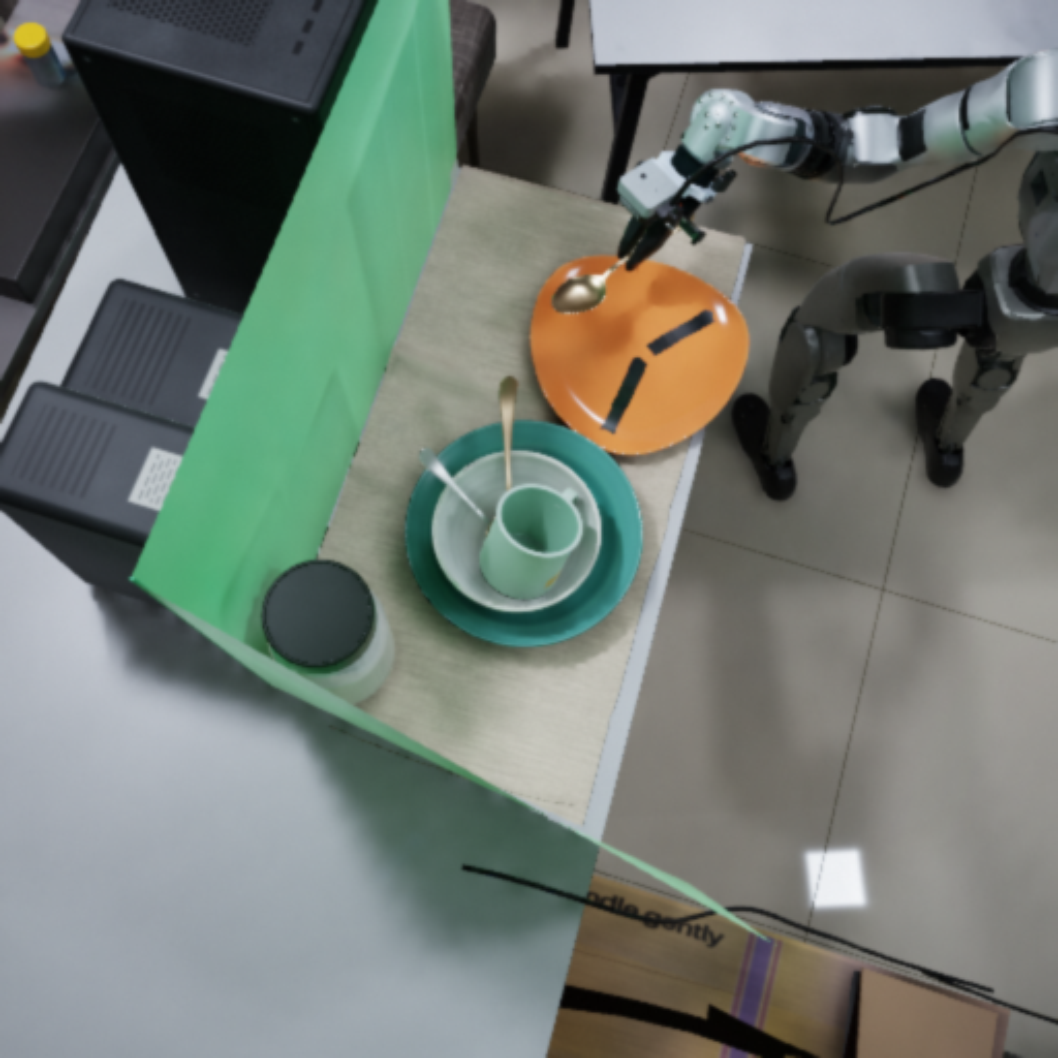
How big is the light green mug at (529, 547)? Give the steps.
True size ≈ 11.7 cm
Endpoints: (510, 599), (551, 489)
Size in the image = √((551 − 510)² + (599 − 489)²) = 117 px
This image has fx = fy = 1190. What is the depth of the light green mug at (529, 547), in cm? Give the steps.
Depth = focal length × true size / size in the image = 1190 × 11.7 / 117 = 119.0 cm
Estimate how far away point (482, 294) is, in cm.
135.6
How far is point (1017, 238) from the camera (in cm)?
227.5
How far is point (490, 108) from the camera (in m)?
2.333
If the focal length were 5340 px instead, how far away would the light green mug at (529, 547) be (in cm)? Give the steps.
Depth = focal length × true size / size in the image = 5340 × 11.7 / 117 = 534.0 cm
